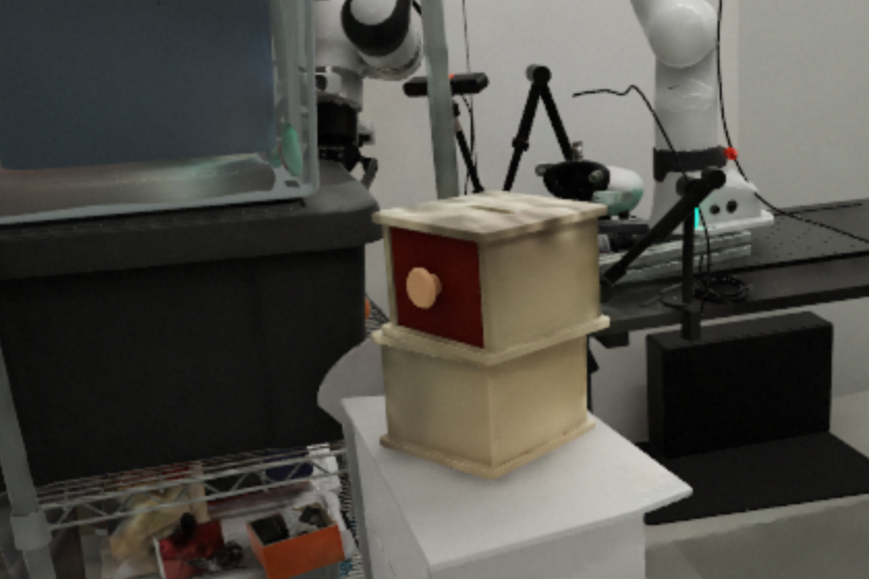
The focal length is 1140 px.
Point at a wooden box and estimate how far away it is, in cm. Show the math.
Pixel: (463, 279)
Endpoints: (387, 287), (599, 268)
Apparent size = √((599 - 387)² + (287 - 268)²) = 213 px
Physical size ≈ 20.6 cm
Distance from the camera = focal length × physical size / apparent size = 1140 × 20.6 / 213 = 110.3 cm
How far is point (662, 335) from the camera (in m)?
3.063
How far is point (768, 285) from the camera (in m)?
1.862
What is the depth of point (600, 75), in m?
2.850
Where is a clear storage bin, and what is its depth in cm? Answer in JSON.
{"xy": [40, 69], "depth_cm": 116.8}
